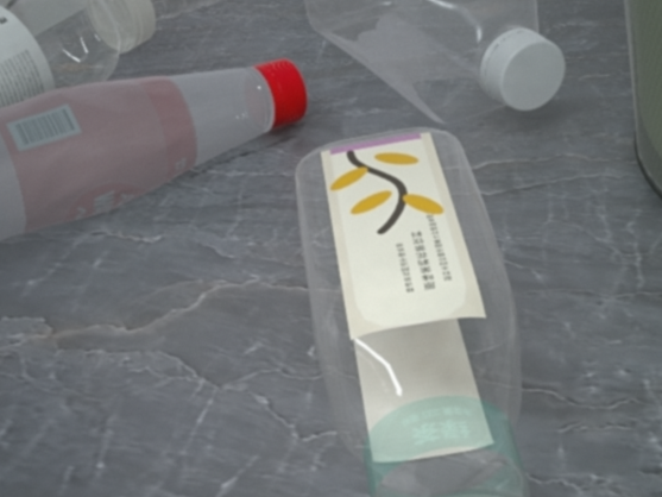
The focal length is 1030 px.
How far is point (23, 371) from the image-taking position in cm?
35.8

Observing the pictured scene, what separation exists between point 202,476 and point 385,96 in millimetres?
250

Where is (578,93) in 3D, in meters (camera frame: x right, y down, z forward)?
(0.109, -0.069, 0.469)

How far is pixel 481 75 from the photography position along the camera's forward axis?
0.425m

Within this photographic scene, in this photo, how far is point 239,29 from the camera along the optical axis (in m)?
0.611

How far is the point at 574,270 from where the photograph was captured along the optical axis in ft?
1.177

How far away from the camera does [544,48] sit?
0.413 meters

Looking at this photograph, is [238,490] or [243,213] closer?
[238,490]

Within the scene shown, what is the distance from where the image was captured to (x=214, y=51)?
23.09 inches

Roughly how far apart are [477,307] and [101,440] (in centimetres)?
13.2

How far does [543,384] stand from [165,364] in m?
0.125

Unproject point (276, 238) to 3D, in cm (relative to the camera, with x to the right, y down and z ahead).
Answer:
(-2.2, -0.4, 40.6)

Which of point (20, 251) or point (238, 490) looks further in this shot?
point (20, 251)

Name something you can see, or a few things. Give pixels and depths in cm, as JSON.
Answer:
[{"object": "clear plastic bottle", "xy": [413, 2], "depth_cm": 43.6}]

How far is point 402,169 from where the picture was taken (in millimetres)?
309

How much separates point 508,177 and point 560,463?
6.20 inches

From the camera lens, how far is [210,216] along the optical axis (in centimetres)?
42.9
